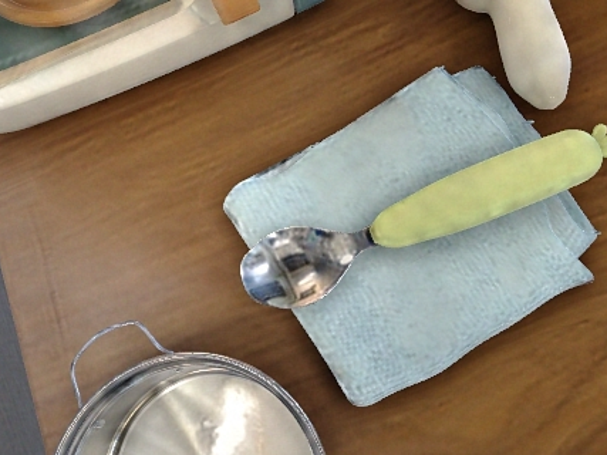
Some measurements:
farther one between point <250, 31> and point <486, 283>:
Point <250, 31>
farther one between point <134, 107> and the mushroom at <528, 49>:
Point <134, 107>
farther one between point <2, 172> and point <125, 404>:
Point <2, 172>
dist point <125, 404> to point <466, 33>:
21 cm
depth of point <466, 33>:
22 cm
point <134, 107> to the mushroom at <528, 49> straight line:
17 cm
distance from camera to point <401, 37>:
22 cm
